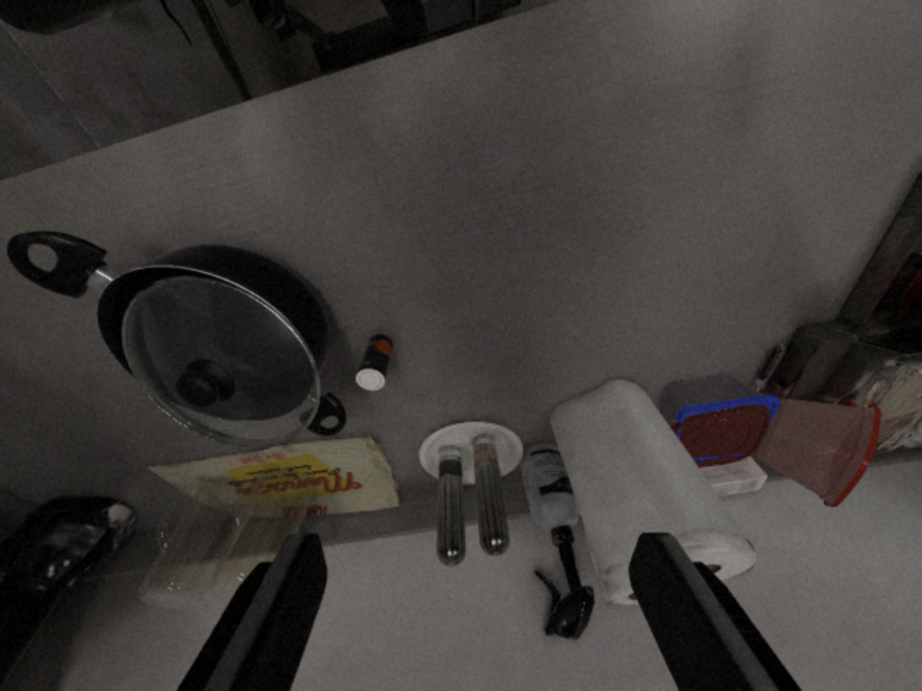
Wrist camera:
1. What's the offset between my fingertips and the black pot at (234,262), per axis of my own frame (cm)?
27 cm to the left, 3 cm up, 30 cm forward
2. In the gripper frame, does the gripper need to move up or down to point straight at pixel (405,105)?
up
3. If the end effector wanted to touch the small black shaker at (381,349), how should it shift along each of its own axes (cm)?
13 cm to the left, 11 cm down, 36 cm forward
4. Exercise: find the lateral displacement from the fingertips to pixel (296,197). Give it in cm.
21 cm to the left
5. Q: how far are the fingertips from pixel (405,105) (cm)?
40 cm
